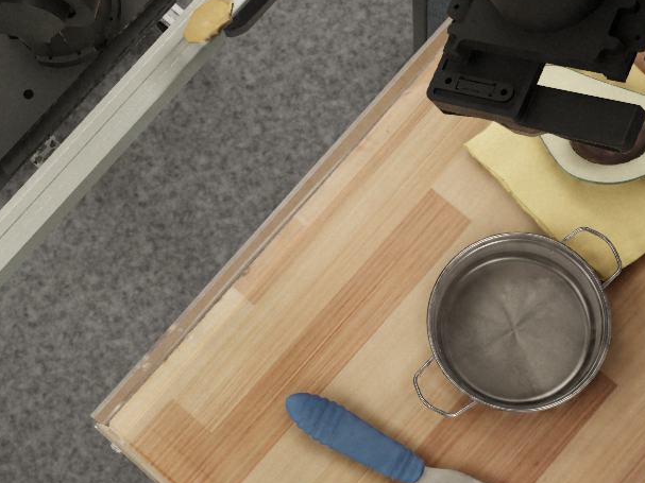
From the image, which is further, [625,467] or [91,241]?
[91,241]

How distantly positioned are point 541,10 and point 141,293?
2.951 ft

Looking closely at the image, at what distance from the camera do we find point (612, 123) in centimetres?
65.0

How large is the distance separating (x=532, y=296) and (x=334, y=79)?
70.7 centimetres

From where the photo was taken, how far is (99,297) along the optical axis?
148.6 cm

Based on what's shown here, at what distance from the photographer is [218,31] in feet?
2.928

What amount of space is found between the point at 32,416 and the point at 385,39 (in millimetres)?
511

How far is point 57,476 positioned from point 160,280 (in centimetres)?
21.2

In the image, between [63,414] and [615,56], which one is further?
[63,414]

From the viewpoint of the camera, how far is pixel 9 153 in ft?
2.879

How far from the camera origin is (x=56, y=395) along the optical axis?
4.810 feet

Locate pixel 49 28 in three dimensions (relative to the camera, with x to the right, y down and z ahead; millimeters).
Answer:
(-143, -111, 791)

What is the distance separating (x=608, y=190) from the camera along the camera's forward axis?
856mm

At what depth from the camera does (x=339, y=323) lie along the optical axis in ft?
2.807

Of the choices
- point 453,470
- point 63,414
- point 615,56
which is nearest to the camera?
point 615,56

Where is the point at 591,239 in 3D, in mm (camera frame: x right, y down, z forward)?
(150, -1, 849)

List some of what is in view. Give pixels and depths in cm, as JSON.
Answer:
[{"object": "blue-handled utensil", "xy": [373, 453], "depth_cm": 82.7}, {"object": "golden-tan scrap", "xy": [204, 30], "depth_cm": 89.2}, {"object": "silver pot", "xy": [522, 325], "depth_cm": 84.7}]

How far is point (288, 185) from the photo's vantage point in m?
1.500
